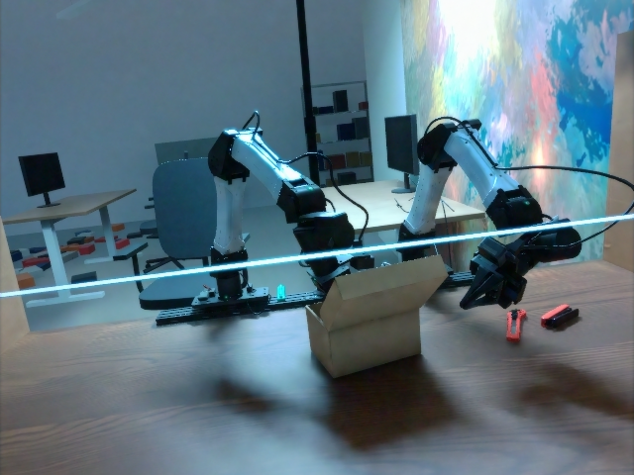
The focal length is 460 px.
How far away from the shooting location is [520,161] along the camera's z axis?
1814mm

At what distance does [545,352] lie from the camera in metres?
0.883

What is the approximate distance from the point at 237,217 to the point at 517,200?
62.5 centimetres

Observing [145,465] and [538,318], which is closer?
[145,465]

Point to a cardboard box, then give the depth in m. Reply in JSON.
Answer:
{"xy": [387, 316], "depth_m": 0.881}

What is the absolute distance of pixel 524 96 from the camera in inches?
68.03

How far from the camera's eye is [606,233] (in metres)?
1.314

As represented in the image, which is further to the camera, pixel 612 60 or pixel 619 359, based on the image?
pixel 612 60

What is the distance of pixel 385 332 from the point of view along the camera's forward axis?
88.9 cm

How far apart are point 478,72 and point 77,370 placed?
6.378ft

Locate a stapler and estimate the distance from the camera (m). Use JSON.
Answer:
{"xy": [557, 317], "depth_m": 0.975}

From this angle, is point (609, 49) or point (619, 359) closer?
point (619, 359)

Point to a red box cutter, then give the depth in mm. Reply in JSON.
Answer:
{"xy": [515, 321], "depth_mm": 1008}

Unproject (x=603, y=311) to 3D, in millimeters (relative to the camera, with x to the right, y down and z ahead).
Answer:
(635, 163, 1026)

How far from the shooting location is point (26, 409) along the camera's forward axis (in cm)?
88.2

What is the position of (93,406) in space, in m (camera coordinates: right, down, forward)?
(-0.418, 0.316, 0.867)

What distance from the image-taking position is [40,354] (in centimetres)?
111.4

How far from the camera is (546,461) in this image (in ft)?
2.027

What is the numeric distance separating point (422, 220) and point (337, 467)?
0.662 metres

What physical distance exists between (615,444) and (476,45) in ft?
6.110
